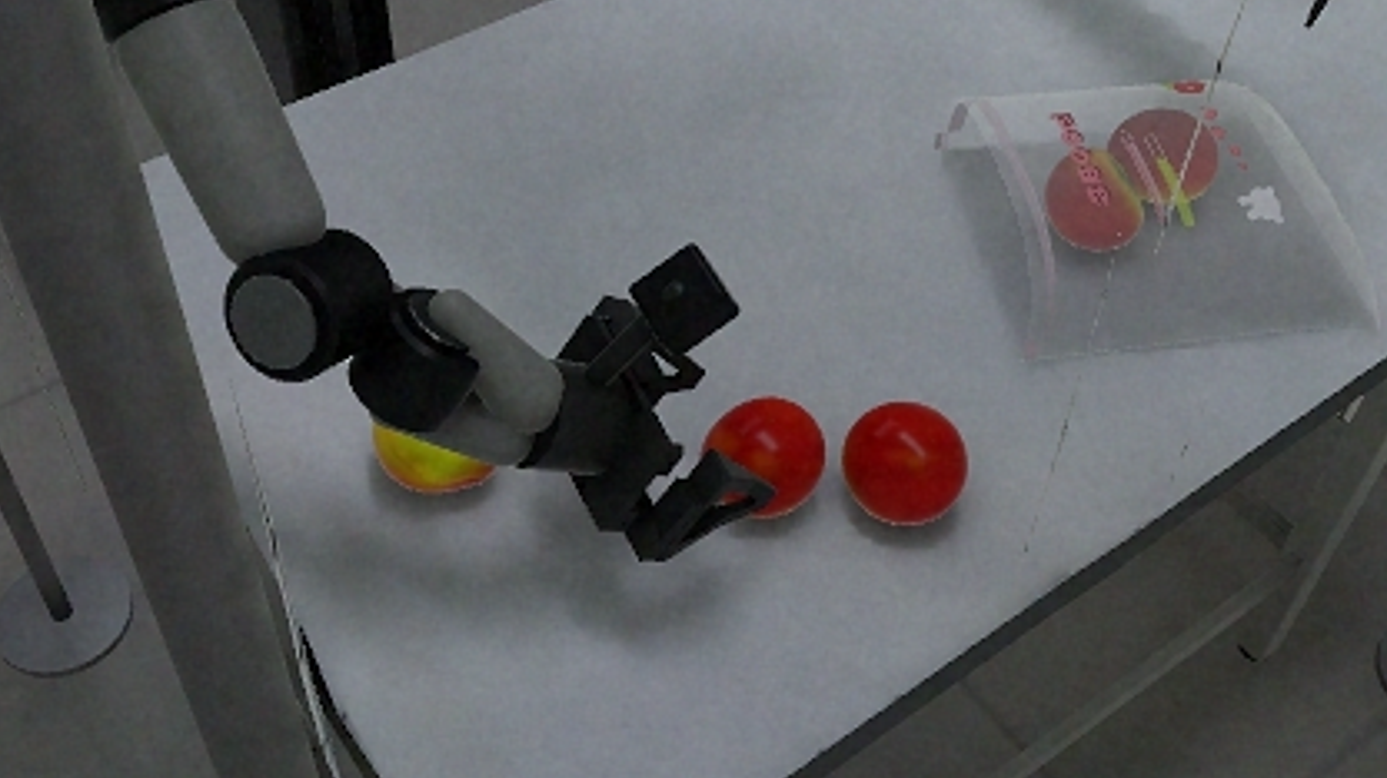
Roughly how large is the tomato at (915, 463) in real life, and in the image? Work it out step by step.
Actual size ≈ 7.1 cm
Opposite edges: (842, 463), (967, 463)
Size in the image = 967 - 842 = 125 px
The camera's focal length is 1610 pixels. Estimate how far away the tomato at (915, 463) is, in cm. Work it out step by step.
Distance from the camera = focal length * actual size / size in the image = 1610 * 7.1 / 125 = 91.4 cm
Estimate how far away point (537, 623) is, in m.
0.875
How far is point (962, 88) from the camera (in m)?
1.202
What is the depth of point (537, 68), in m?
1.200
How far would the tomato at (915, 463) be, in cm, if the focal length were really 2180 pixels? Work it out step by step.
Distance from the camera = focal length * actual size / size in the image = 2180 * 7.1 / 125 = 123.8 cm
